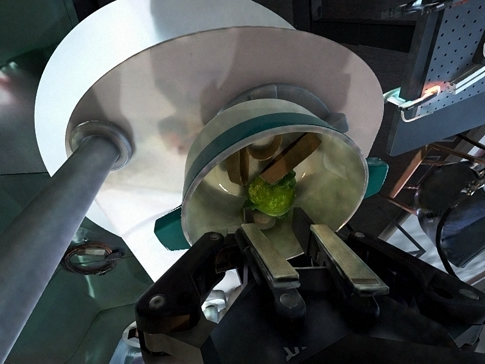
(1) How far are the pincers' tips from pixel (x=372, y=95)? I need it in millimeters.
Solution: 150mm
(2) Which vertical way does the arm shift, in its camera's picture, to aim straight at pixel (x=165, y=112)?
Solution: Up
(3) Give the fingertip-relative position of pixel (x=232, y=290), gripper frame. I need it in millimeters.
Solution: 39mm to the left, 232mm down, 162mm forward
(4) Estimate the left/right move needed to align the gripper with pixel (x=165, y=112). I need it in millimeters.
Solution: 86mm to the left
(5) What depth does the camera see pixel (x=165, y=112) at? I need it in millimeters.
Solution: 160mm
